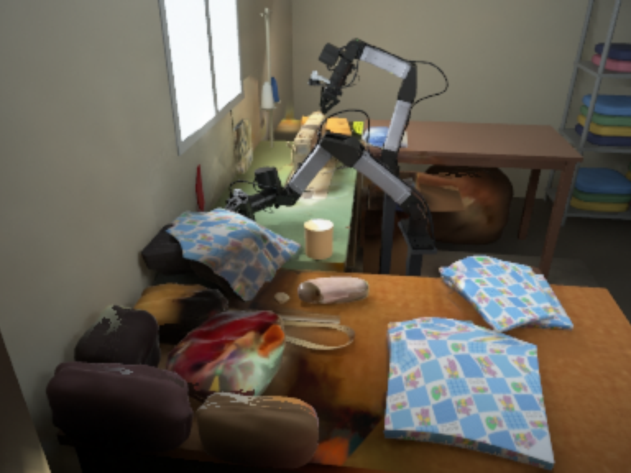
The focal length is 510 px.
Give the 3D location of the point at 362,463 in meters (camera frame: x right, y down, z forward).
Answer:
(0.083, 0.405, 0.913)

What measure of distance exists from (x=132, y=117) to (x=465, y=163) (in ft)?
5.871

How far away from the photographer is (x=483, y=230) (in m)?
3.025

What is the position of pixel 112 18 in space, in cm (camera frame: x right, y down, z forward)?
(-43.5, -46.7, 110.1)

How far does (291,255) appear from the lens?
1486 mm

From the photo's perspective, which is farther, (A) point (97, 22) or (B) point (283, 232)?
(B) point (283, 232)

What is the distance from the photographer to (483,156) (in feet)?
8.180

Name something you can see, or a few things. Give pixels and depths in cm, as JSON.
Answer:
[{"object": "clear plastic ruler", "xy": [298, 317], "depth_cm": 129.0}, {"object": "blue printed fabric", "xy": [482, 276], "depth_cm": 132.6}]

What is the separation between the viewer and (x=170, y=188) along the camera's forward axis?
57.92 inches

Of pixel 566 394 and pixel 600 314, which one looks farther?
pixel 600 314

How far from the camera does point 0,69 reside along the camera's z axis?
0.779 metres

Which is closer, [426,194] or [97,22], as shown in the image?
[97,22]

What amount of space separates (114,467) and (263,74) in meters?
2.080

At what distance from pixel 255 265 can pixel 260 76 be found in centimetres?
153.5

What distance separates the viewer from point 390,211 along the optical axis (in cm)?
212.7

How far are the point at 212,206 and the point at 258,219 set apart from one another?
219 millimetres

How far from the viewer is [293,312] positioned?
130.9 centimetres

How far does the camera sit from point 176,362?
103.1cm
